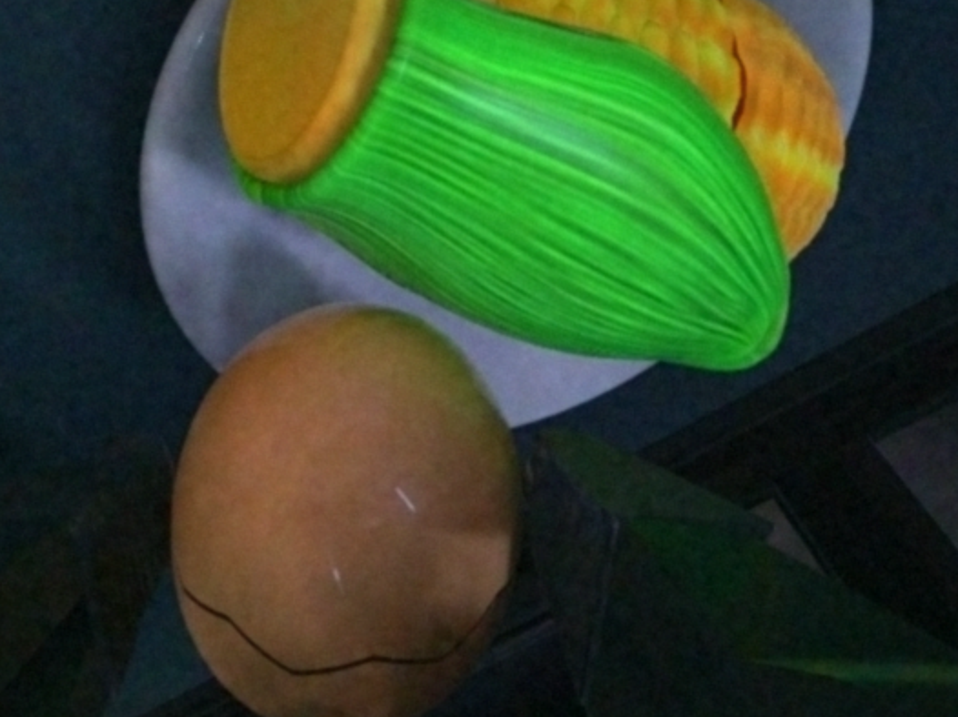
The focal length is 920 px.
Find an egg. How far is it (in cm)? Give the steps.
Location: (334, 534)
Endpoints: (327, 304), (362, 658)
Span in pixels = √((362 − 327)² + (658 − 304)²) = 356 px
Actual span ≈ 3.6 cm
Distance from the camera = focal length × actual span / span in pixels = 920 × 3.6 / 356 = 9.3 cm
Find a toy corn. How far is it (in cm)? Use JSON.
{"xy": [472, 159], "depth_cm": 7.6}
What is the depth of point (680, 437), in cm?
19.9
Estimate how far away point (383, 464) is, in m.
0.087
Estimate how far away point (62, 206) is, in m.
0.119
